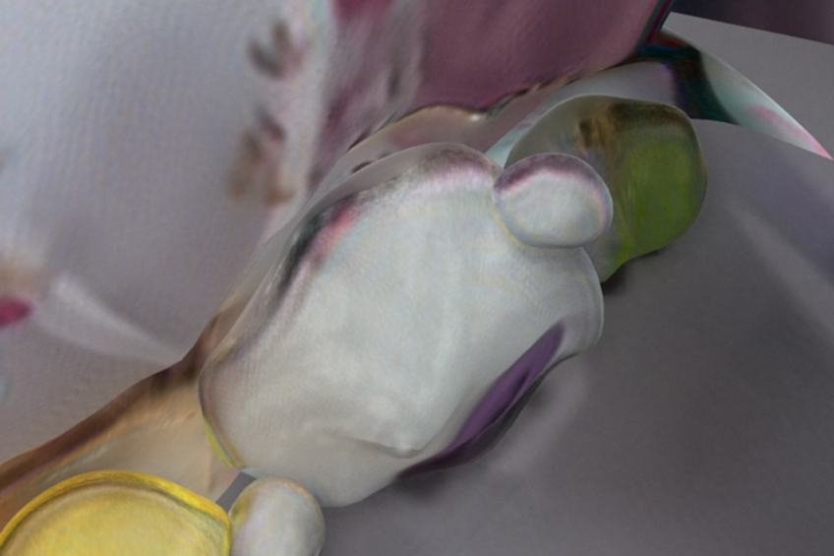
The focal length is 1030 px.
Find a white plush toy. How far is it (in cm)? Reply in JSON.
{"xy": [459, 302], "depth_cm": 29.6}
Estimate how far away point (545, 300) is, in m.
0.327
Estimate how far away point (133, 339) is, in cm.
26.8
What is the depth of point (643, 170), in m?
0.394
